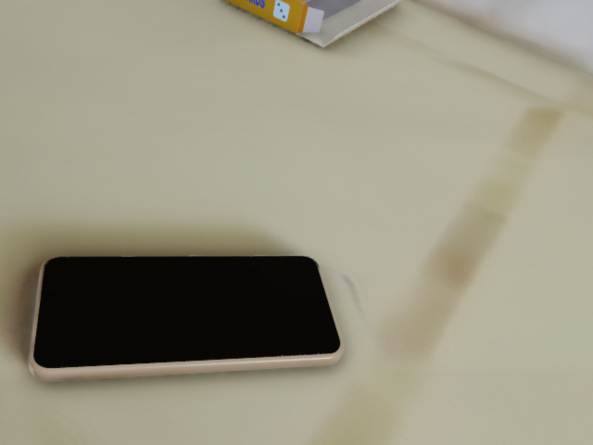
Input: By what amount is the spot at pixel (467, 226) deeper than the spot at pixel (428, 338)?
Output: 3.6 inches
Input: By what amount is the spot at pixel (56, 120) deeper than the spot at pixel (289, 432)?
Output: 5.9 inches
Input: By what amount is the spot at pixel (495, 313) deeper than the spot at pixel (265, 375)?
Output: 2.8 inches
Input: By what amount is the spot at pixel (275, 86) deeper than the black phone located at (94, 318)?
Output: 9.5 inches
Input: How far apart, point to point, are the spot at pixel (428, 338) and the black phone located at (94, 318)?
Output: 7.8 inches
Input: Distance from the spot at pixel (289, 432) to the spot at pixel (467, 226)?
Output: 9.1 inches
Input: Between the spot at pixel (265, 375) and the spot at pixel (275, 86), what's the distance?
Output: 12.4 inches
